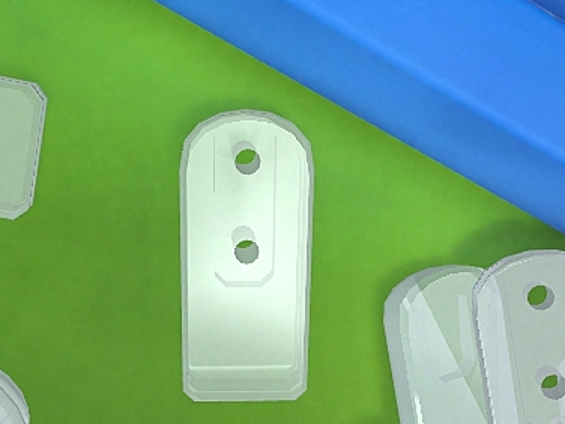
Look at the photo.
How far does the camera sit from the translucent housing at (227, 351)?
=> 13.9 cm
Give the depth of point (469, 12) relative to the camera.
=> 11.4 cm
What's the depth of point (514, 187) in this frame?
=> 14.0 cm
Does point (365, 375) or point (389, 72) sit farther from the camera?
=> Point (365, 375)
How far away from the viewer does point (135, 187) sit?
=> 14.2 cm
